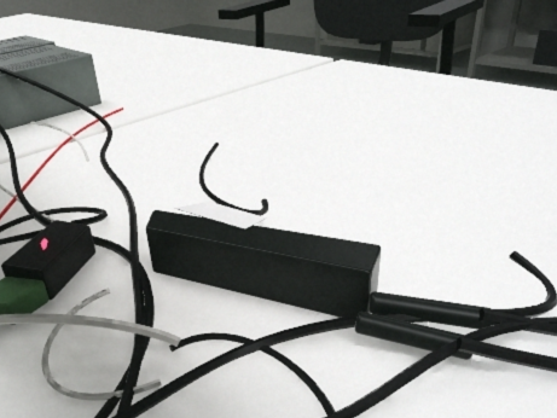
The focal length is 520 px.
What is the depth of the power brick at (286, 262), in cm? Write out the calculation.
Real span ≈ 12.3 cm
Edge pixels: (146, 228), (377, 284)
Apparent span = √((377 − 146)² + (284 − 228)²) = 238 px
Depth = focal length × real span ÷ apparent span = 520 × 12.3 ÷ 238 = 26.9 cm
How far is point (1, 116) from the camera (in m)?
0.558
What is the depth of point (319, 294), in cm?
24.9
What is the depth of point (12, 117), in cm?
56.5
